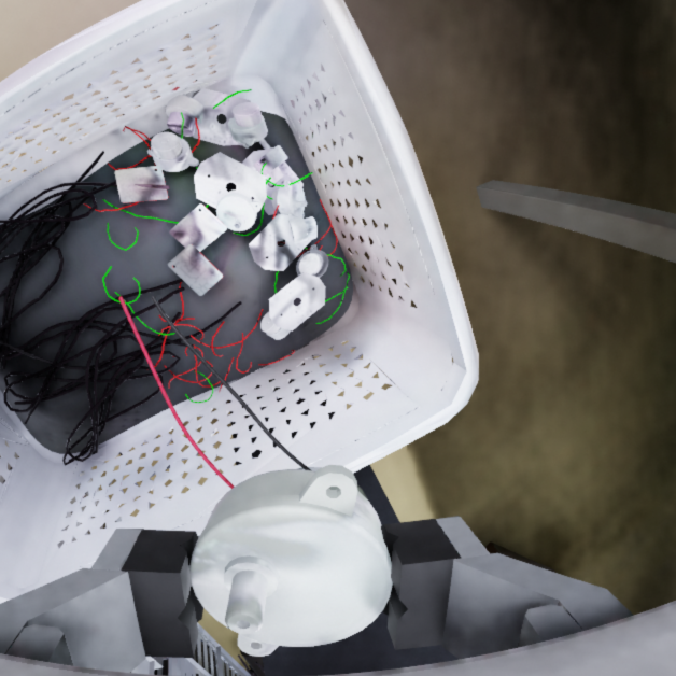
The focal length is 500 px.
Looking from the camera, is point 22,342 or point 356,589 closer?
point 356,589

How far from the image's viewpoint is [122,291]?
0.46 meters

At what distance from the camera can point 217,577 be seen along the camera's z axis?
7.6cm

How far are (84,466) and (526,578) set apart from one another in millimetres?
593

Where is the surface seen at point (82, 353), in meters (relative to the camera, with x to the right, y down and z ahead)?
(-0.255, 0.015, 0.458)

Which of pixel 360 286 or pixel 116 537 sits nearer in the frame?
pixel 116 537

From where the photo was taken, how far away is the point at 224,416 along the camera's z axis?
1.718 ft

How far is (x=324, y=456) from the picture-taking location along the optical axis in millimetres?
411

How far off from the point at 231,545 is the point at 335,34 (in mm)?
321

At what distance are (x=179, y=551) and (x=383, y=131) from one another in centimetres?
30.5

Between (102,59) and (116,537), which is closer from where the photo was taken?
(116,537)

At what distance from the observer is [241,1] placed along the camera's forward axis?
0.974ft

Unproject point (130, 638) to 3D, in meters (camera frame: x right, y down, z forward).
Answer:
(-0.031, 0.047, 0.064)

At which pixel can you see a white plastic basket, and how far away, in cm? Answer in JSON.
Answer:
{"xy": [282, 22], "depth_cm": 33.5}

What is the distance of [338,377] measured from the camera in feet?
1.64

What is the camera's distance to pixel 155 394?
0.52 metres

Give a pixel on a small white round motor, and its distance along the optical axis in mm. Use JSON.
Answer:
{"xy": [319, 525], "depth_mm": 74}

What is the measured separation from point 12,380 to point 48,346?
0.237 feet

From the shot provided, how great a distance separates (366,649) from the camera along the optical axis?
312 millimetres
